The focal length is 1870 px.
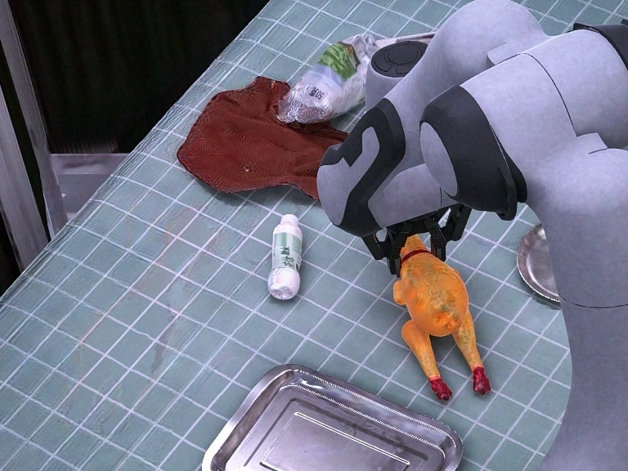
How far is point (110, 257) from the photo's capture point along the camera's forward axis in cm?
230.8

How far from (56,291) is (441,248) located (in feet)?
1.55

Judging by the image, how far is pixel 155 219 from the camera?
2343mm

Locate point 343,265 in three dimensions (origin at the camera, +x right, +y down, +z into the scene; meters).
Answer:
(0.036, 0.036, 2.266)

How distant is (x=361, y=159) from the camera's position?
182.7 cm

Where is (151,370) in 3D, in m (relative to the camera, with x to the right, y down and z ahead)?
(-0.190, 0.157, 2.189)

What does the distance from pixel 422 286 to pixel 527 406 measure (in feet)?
0.59

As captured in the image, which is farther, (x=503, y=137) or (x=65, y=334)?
(x=65, y=334)

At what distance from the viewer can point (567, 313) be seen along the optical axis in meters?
1.55

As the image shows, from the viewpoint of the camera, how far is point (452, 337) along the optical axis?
2.18 m

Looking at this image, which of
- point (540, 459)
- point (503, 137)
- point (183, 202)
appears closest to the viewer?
point (503, 137)

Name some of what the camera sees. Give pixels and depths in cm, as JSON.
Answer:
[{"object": "orange rubber chicken", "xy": [423, 280], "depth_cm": 214.7}, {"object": "crumpled plastic bag", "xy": [347, 87], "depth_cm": 240.3}, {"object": "white bottle", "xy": [288, 241], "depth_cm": 225.3}]

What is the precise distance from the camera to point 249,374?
7.125 feet

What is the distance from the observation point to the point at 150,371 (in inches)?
86.13

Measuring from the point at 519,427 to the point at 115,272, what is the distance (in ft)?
1.78

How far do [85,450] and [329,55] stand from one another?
0.62 meters

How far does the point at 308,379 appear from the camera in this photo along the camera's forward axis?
2.15 meters

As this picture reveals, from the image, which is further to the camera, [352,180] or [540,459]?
[540,459]
